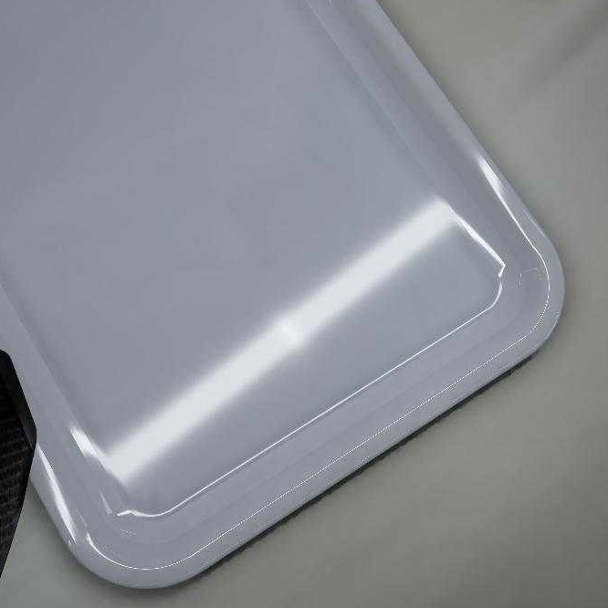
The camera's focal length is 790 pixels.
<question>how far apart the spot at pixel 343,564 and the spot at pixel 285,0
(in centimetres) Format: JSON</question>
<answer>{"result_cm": 21}</answer>
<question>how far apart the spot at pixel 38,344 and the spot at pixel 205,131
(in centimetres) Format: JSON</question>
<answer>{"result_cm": 10}</answer>
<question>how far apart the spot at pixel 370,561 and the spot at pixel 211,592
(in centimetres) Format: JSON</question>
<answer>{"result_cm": 5}</answer>
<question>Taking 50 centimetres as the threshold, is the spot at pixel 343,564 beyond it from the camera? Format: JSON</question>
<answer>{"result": false}</answer>
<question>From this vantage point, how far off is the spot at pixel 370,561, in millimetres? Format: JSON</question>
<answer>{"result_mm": 264}</answer>
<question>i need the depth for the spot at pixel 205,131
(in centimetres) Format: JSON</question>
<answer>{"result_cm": 30}</answer>
